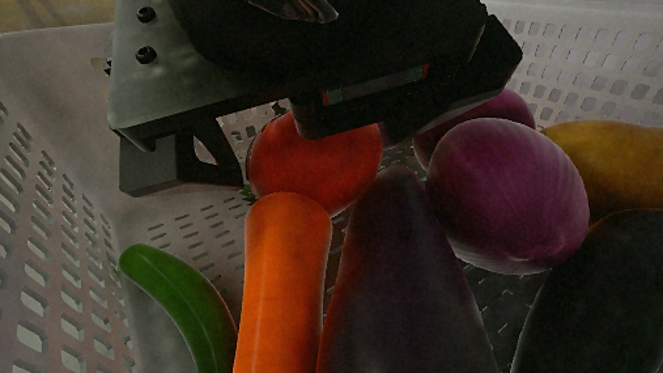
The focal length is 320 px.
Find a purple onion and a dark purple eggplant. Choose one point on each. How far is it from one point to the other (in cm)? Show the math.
Purple onion: pixel (523, 207), depth ≈ 12.1 cm
Dark purple eggplant: pixel (408, 364), depth ≈ 7.0 cm
Offset in the image plane ≈ 6.5 cm
Depth offset = 12.1 - 7.0 = 5.1 cm
Straight-line distance = sqrt(offset in the image plane^2 + depth offset^2) = sqrt(6.5^2 + 5.1^2) = 8.3 cm
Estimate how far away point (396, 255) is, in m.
0.10
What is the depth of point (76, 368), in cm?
12.4
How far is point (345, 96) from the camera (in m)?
0.09
